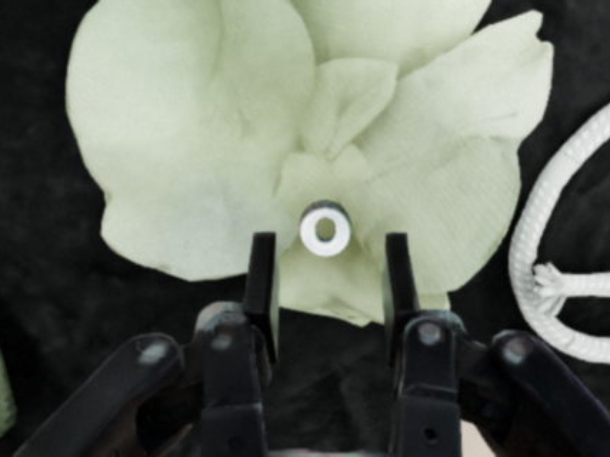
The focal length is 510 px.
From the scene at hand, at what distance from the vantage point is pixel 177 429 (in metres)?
0.13

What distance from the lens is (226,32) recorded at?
19.1 centimetres

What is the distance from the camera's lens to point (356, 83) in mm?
200

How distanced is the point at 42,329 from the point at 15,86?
0.12 meters

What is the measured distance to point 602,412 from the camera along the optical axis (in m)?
0.10

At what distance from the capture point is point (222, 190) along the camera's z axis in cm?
20.5

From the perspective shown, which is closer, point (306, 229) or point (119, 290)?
point (306, 229)

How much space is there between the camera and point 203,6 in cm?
20.9

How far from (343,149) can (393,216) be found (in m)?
0.03

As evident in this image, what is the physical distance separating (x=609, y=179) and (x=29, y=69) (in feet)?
0.95

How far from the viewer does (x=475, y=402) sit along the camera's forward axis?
0.12 meters

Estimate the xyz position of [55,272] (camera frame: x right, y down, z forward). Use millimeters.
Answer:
(-122, 21, 255)

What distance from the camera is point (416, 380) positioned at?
11.0 cm

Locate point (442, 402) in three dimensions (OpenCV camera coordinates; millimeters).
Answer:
(28, 35, 102)

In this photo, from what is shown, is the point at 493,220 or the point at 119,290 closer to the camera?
the point at 493,220

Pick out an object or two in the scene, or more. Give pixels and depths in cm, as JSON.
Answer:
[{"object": "washer", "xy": [343, 240], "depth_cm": 19.7}]

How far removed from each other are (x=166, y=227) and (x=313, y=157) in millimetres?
67

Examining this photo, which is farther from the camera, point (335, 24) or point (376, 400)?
point (376, 400)
